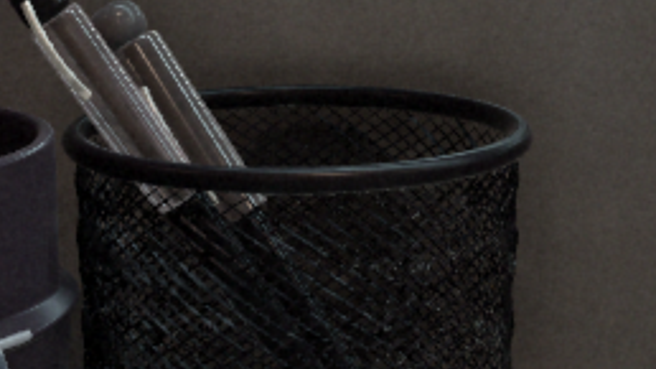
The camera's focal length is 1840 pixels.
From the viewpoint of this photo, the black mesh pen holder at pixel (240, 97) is 38 cm away.
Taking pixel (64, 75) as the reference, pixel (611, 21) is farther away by 5 cm.
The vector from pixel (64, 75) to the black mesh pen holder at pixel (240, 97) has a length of 6 cm.
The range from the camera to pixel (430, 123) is 39 cm.
